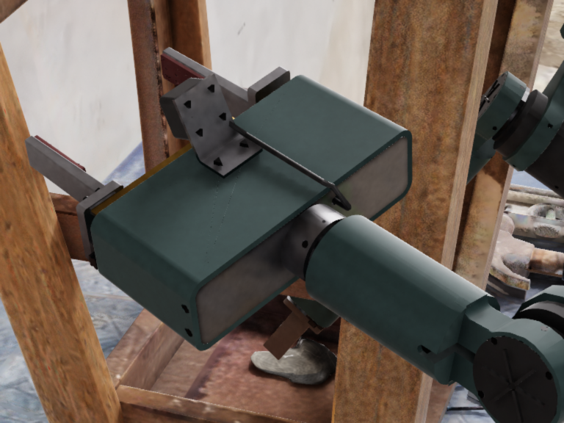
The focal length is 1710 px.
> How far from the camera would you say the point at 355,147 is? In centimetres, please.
84.9
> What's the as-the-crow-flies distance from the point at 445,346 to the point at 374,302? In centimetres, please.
4.0
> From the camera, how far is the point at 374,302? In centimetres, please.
78.6
